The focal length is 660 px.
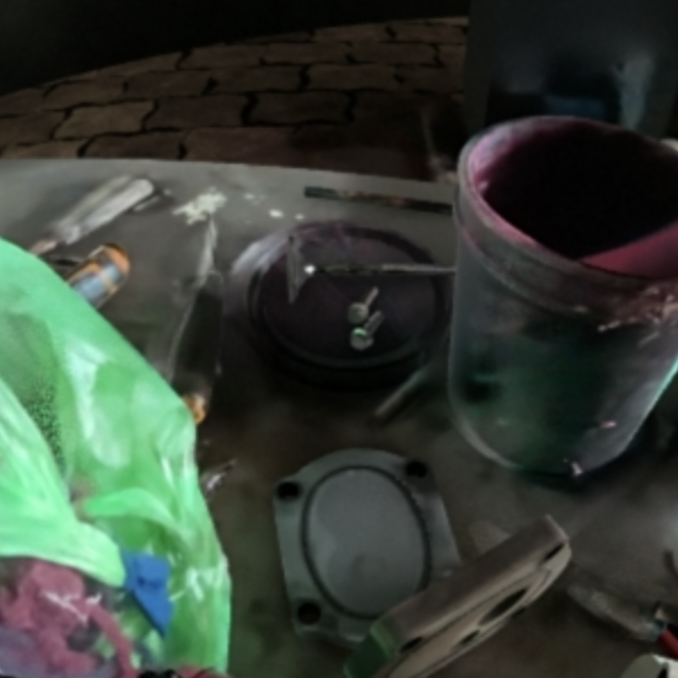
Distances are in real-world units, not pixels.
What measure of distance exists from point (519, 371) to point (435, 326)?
11.6 centimetres

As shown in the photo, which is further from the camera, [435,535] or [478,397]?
[478,397]

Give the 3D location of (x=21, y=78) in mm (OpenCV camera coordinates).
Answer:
(-822, -684, 1481)

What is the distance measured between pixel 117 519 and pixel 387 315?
211 mm

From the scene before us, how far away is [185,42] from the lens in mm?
1587

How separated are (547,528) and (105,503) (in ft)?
0.527

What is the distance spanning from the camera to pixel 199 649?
23.3 centimetres

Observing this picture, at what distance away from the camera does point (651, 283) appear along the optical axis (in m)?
0.214

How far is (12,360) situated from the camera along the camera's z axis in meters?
0.235

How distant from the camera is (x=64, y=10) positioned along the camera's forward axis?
140.6 cm

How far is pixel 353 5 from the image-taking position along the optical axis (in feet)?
5.466

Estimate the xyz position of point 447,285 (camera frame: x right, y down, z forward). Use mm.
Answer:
(66, -33, 399)

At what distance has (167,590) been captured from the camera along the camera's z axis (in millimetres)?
233

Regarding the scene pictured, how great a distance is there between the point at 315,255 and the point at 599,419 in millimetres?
217

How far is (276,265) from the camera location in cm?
42.7
